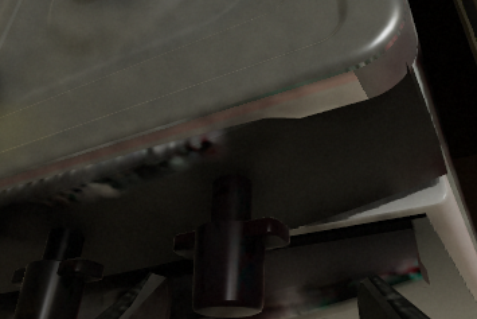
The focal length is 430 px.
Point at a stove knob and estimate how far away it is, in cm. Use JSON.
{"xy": [231, 290], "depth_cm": 13.5}
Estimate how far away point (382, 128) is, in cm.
15.0
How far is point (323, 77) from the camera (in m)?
0.12
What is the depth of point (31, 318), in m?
0.17
